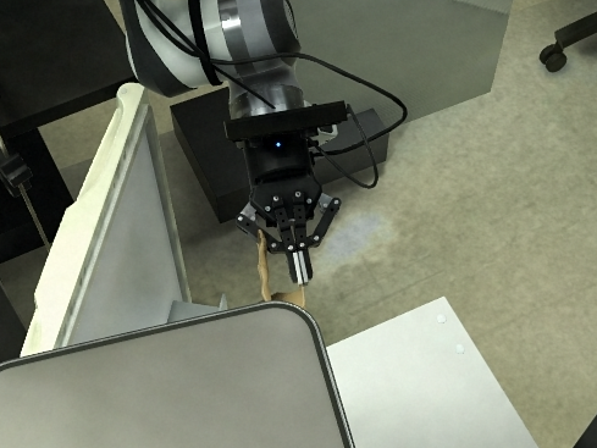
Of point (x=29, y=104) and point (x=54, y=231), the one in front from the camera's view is point (x=29, y=104).
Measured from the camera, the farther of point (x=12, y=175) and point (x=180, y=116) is point (x=180, y=116).
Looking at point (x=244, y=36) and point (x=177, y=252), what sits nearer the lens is point (x=244, y=36).
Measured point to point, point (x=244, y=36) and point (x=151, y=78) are 11.0 cm apart.
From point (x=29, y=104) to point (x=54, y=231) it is 76.3 cm.
